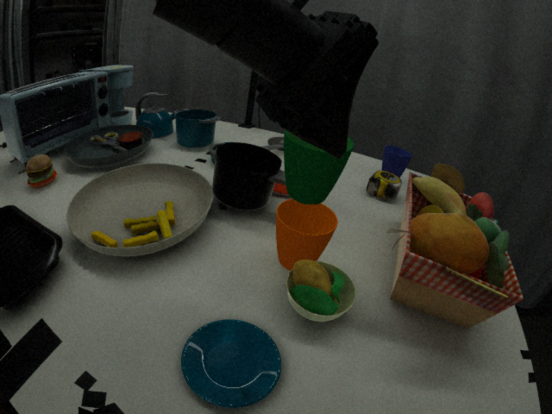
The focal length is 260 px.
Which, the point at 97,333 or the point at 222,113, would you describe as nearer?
the point at 97,333

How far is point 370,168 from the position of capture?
704 mm

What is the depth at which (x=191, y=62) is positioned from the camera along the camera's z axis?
1104 millimetres

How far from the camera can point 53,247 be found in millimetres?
265

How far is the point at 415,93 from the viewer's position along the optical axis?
2.870 feet

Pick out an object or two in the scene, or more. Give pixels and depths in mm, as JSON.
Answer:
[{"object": "light blue toaster oven", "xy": [98, 103], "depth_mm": 610}, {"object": "yellow toy food", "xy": [320, 294], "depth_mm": 268}, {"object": "teal disc", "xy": [236, 362], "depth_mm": 229}]

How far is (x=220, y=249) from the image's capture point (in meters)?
0.37

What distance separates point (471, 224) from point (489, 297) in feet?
0.32

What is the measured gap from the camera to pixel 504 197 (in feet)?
3.02

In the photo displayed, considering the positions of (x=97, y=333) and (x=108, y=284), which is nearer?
(x=97, y=333)

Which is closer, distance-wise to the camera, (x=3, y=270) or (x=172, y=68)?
(x=3, y=270)

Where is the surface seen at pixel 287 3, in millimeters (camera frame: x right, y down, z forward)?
(7, -130, 133)

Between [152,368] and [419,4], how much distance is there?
123.5 cm

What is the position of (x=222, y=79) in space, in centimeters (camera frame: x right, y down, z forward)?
(-25.0, -59.0, 110.6)

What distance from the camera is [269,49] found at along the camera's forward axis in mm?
143

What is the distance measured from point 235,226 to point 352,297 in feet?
0.71

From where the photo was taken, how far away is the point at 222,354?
9.26 inches

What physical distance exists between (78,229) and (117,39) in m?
1.47
